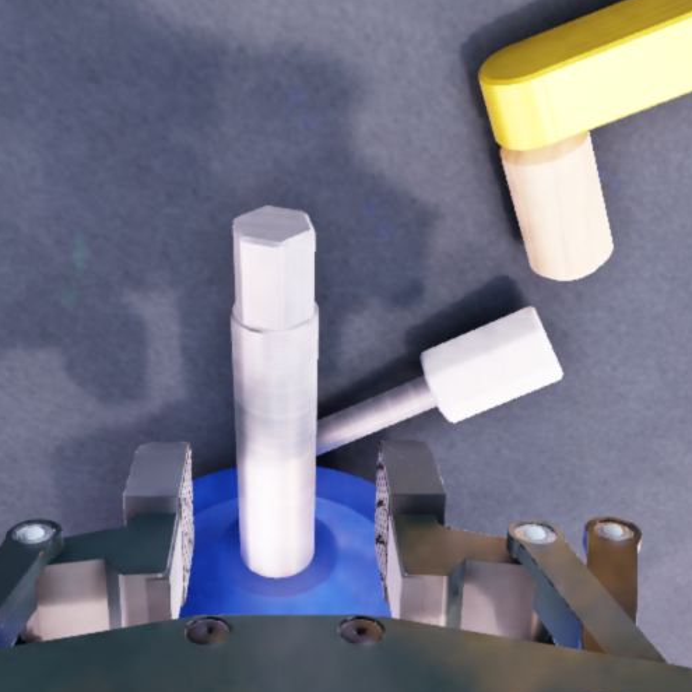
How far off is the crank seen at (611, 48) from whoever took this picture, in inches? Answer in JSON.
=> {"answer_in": 6.0}
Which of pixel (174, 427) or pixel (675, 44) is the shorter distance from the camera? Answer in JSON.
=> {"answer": "pixel (675, 44)"}
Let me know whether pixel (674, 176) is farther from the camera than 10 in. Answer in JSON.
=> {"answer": false}
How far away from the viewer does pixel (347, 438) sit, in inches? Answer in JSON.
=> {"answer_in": 7.4}
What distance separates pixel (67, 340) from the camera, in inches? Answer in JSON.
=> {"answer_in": 6.8}
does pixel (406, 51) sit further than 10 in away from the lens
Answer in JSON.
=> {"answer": false}
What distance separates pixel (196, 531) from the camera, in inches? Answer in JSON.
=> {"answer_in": 6.9}
